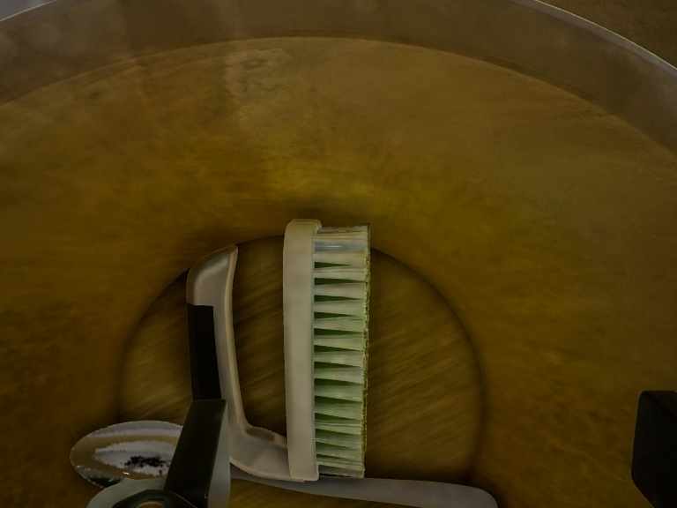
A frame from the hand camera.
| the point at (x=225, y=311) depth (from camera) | 27.5 cm |
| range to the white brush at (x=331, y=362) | 26.4 cm |
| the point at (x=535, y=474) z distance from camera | 29.8 cm |
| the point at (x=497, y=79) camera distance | 16.2 cm |
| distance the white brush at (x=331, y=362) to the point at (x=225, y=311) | 4.4 cm |
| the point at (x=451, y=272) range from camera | 29.0 cm |
